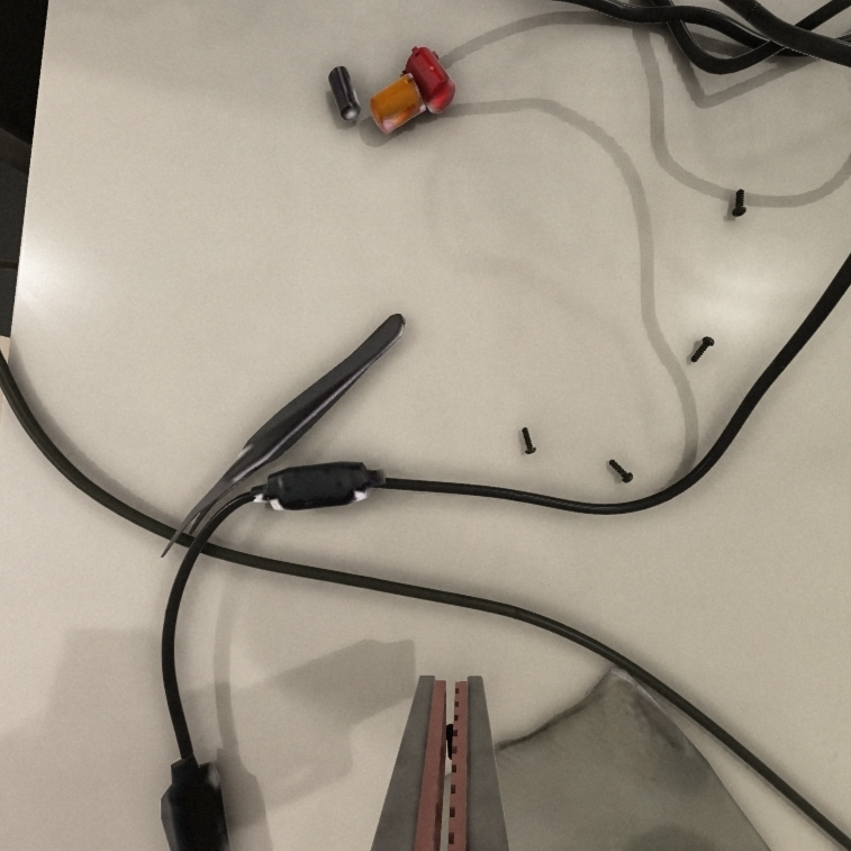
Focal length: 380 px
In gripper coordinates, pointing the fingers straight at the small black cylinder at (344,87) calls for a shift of 3.5 cm to the left and 18.3 cm up.
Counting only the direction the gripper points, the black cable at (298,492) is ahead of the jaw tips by 2.5 cm.
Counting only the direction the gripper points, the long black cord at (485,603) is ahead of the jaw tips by 3.1 cm.
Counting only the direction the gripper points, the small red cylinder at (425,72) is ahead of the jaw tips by 2.6 cm.
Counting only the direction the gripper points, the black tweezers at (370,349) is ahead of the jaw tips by 3.3 cm.
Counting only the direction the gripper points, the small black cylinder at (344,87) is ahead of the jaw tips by 3.0 cm.
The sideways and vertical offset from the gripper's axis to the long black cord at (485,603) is 1.0 cm to the right and 1.5 cm up.
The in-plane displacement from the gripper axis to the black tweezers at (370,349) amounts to 2.8 cm to the left and 10.1 cm up.
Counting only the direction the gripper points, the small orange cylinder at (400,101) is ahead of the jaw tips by 2.7 cm.
